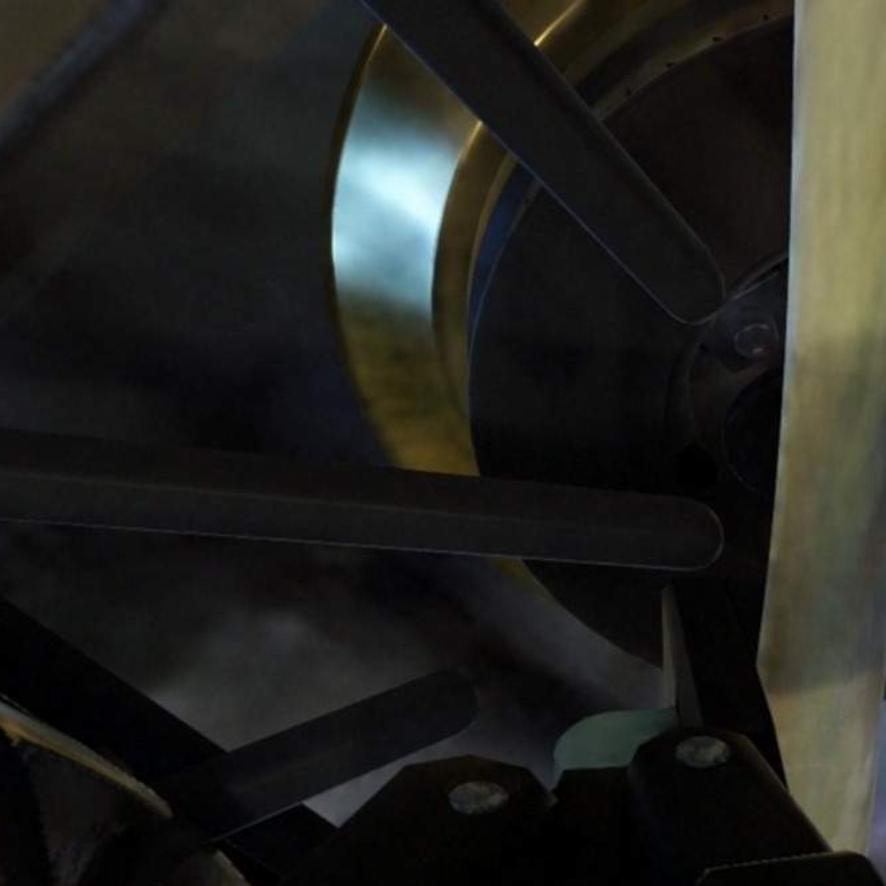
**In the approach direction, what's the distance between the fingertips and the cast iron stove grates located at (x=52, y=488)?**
0.7 centimeters

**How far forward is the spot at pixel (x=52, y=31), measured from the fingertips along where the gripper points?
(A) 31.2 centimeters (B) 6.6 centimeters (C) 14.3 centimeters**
(B) 6.6 centimeters

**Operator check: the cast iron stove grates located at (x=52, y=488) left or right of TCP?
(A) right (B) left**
(B) left

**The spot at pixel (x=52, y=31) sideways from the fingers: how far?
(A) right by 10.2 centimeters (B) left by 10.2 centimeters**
(B) left by 10.2 centimeters

